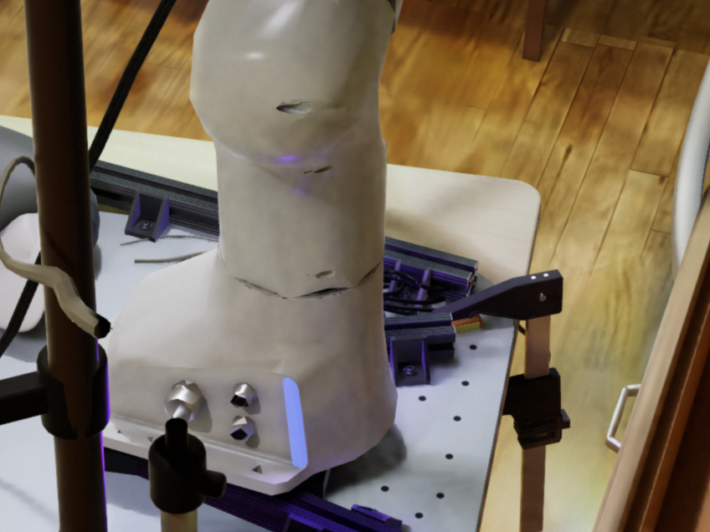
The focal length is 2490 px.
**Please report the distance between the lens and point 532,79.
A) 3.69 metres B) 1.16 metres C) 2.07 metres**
A) 3.69 metres

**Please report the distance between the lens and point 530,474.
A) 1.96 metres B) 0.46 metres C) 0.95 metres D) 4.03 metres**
A) 1.96 metres

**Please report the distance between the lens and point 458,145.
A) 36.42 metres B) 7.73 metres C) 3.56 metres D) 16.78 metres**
C) 3.56 metres

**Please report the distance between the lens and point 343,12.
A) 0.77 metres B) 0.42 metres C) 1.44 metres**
C) 1.44 metres

